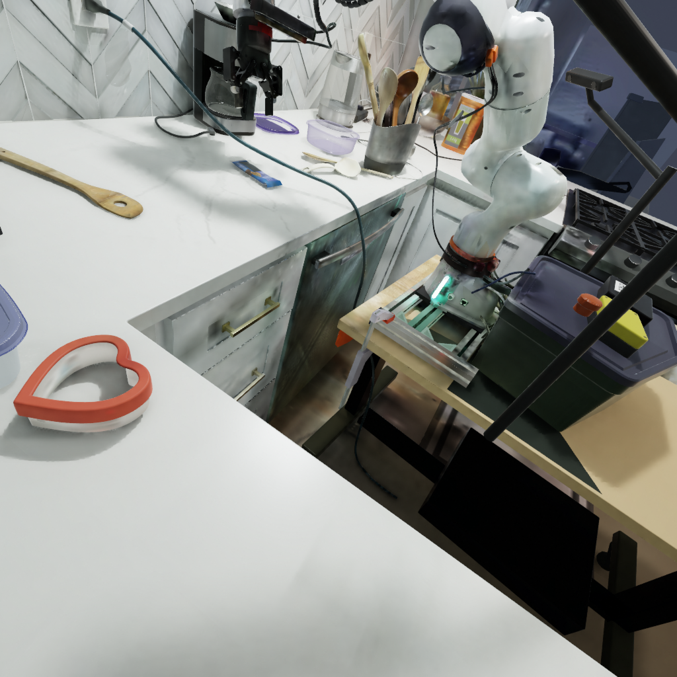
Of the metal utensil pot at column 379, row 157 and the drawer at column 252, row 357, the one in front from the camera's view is the drawer.
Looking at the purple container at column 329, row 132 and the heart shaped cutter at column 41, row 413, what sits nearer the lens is the heart shaped cutter.
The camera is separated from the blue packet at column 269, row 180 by 87.1 centimeters.
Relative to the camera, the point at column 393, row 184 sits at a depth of 114.6 centimeters.
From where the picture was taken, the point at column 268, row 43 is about 78.0 centimeters away.
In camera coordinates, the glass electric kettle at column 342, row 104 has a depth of 138.4 centimeters.
